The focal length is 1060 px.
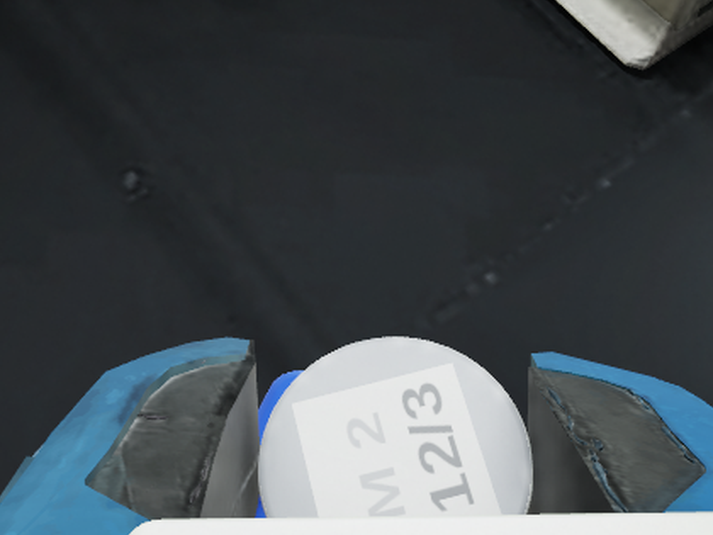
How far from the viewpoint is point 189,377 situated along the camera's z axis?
0.16 metres

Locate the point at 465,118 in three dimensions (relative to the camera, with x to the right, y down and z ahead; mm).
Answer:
(47, -64, 454)

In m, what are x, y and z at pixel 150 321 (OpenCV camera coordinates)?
(-0.073, 0.019, 0.384)

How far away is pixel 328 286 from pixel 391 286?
2.4cm

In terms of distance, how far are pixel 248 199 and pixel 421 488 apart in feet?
0.91

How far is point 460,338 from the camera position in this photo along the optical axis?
39.6 centimetres

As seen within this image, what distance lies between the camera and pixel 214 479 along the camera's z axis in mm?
126

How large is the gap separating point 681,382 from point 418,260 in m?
0.11

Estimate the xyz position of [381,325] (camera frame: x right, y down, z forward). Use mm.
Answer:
(9, 22, 395)

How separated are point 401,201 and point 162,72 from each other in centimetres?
11.3

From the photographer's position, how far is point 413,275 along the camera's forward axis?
0.41 m

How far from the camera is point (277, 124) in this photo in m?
0.44

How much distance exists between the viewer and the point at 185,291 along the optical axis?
15.45 inches

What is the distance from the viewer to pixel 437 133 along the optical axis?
447 millimetres

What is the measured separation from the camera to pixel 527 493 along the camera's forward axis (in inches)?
5.85

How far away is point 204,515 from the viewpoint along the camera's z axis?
114mm

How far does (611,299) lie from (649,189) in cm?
6.1
